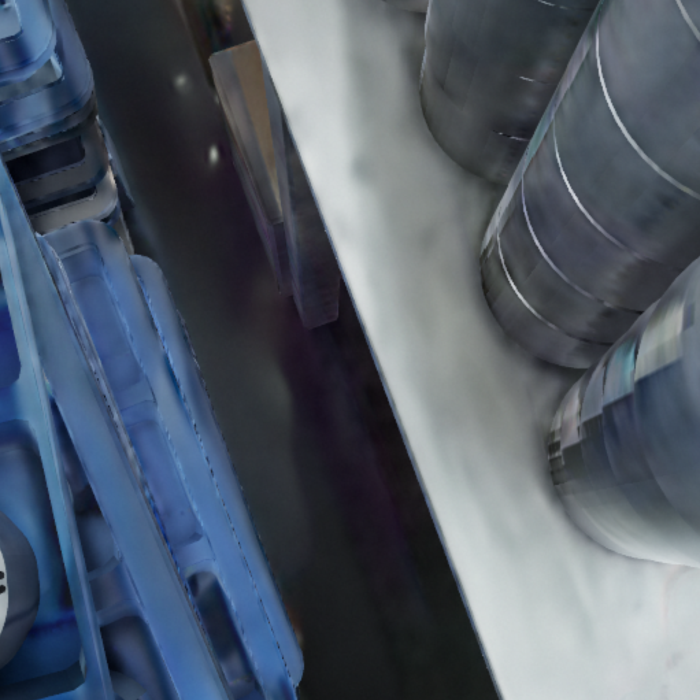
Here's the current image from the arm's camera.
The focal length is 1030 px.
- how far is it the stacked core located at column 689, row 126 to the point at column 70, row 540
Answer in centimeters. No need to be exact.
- Straight line: 26cm.
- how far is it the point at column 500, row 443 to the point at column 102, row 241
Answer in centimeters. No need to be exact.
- Straight line: 41cm.
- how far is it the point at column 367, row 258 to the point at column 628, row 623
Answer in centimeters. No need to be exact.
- Straight line: 16cm.
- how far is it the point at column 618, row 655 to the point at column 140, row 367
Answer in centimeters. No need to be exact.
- Straight line: 42cm.
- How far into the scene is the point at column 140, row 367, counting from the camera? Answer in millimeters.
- 699mm or so.
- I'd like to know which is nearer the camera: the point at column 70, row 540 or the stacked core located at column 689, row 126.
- Should be the stacked core located at column 689, row 126.
